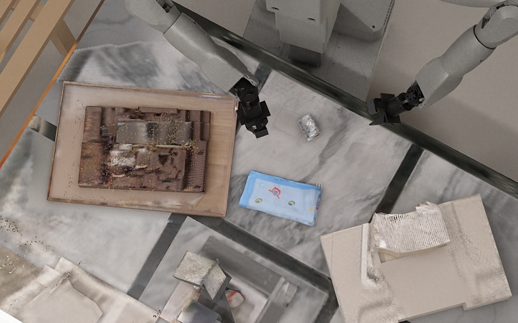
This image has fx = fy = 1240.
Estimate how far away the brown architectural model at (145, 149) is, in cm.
426.7
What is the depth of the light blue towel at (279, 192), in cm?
417.1
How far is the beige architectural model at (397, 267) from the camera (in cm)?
406.0
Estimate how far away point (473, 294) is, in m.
4.048
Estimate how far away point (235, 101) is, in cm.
432.0
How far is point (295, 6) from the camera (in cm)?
381.7
